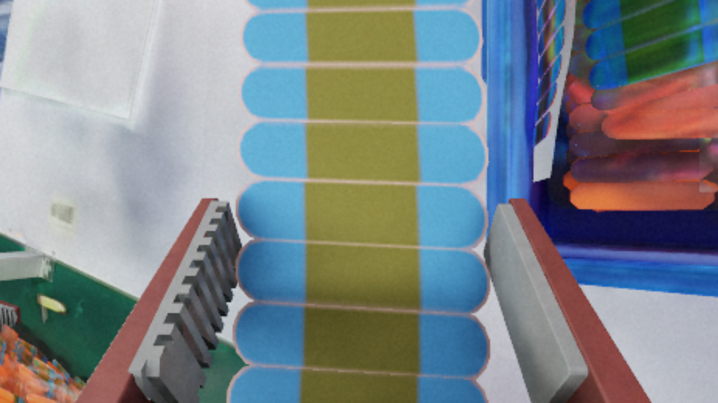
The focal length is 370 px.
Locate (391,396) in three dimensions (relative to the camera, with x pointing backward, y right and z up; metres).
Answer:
(-0.088, 0.008, -0.046)

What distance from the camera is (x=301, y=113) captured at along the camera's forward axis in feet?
0.31

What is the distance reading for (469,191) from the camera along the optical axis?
92 mm

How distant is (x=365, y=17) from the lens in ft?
0.32

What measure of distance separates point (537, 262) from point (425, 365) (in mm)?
37

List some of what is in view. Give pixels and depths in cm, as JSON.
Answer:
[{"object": "metal post", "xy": [3, 262], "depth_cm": 63.1}, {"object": "blue bin", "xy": [675, 281], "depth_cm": 14.2}]

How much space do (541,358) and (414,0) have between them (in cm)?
8.8

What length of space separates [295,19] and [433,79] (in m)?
0.04

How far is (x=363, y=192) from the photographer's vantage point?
0.304 feet

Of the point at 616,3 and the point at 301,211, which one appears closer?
the point at 301,211

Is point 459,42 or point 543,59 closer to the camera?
point 459,42

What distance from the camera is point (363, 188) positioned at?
9.3 cm

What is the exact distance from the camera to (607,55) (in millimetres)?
180

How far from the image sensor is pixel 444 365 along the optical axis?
0.09 meters

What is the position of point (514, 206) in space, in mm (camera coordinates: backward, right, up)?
(-86, 36, -1)

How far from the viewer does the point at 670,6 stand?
0.16 m

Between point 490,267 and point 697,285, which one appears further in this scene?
point 697,285
